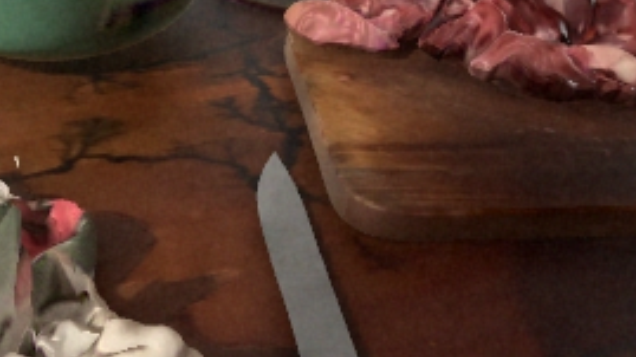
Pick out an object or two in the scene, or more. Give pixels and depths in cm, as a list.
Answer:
- knife [327, 351]: 25.3 cm

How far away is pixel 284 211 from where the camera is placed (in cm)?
32.5

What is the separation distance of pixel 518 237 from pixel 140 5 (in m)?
0.271

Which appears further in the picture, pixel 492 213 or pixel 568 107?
pixel 568 107

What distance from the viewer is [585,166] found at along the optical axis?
0.369 meters

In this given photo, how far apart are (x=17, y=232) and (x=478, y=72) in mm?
325

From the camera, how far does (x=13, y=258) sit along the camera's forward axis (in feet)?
0.610

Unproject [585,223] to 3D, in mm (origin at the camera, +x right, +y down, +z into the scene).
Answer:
(131, 27, 345)

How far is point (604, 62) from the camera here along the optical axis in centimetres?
41.4

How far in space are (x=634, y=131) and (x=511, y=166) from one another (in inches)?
3.62

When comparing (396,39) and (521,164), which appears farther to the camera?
(396,39)

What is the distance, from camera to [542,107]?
41.5 cm

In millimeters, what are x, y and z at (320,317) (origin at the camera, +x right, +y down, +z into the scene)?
(-1, 64, 267)

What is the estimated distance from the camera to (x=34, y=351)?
7.71 inches

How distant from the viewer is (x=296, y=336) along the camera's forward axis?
25.8 cm

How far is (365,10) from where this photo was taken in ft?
1.481

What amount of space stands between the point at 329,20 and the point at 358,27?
0.064 ft

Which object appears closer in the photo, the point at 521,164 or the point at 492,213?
the point at 492,213
